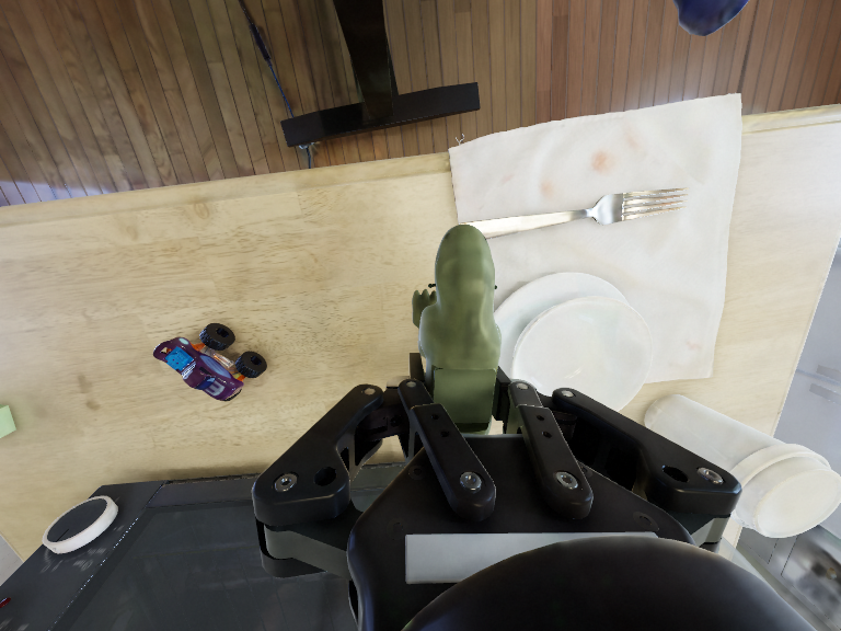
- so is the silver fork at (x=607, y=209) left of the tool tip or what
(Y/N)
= N
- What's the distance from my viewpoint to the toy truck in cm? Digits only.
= 24.0
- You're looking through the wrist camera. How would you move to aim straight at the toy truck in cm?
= left 20.3 / down 3.5
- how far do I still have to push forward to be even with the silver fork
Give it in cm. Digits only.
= 10.9
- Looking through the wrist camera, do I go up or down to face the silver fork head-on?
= up
